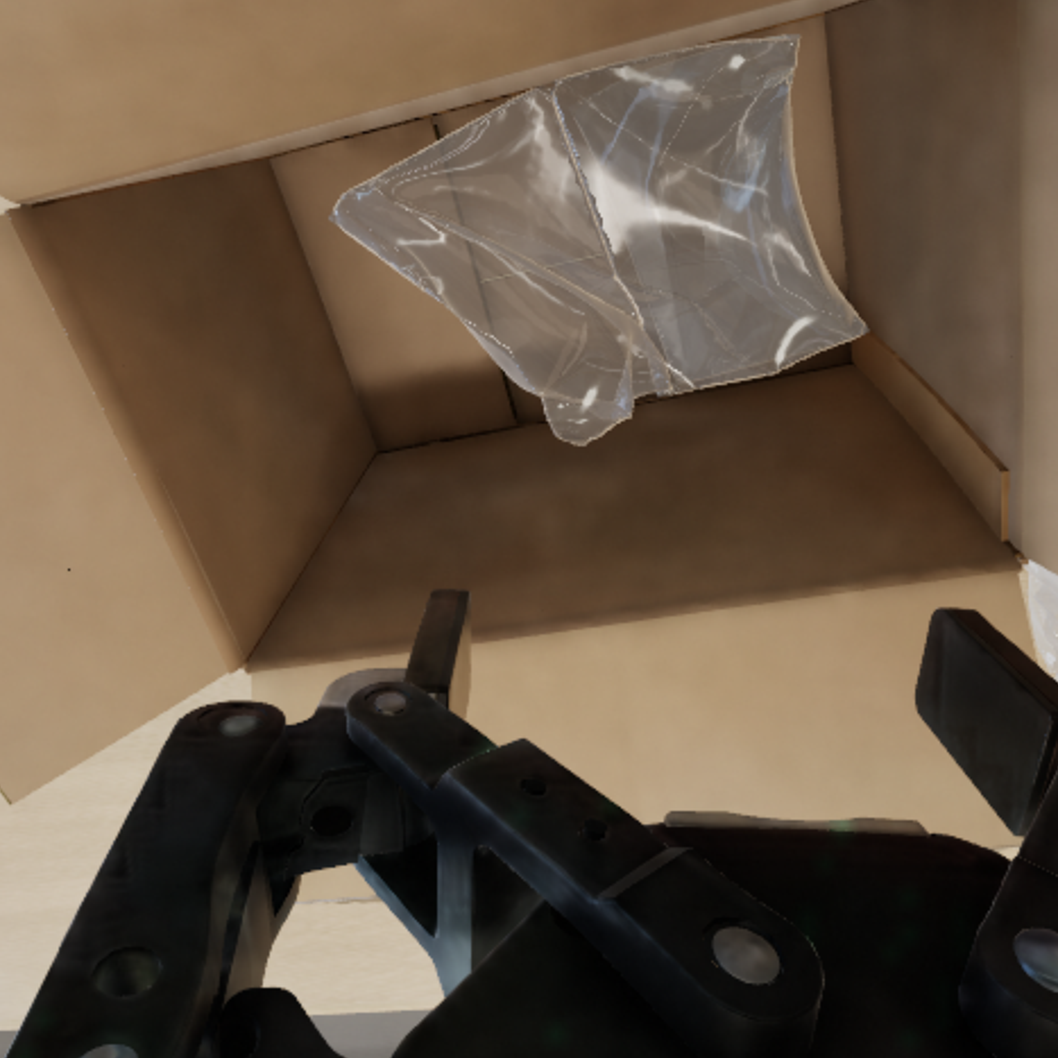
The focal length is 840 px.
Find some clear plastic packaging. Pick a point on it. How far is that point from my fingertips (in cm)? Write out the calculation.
Where the fingertips would meet: at (690, 619), depth ≈ 17.0 cm
Clear plastic packaging: at (642, 214), depth ≈ 41.7 cm
Ahead = object depth - fingertip depth = 41.7 - 17.0 = 24.7 cm
Right of the fingertips ≈ 2.7 cm
Down from the fingertips ≈ -17.9 cm
Total distance = √(ahead² + right² + down²) = √(24.7² + 2.7² + (-17.9)²) = 30.6 cm
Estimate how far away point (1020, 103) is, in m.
0.257
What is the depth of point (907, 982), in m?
0.075
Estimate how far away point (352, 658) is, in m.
0.373
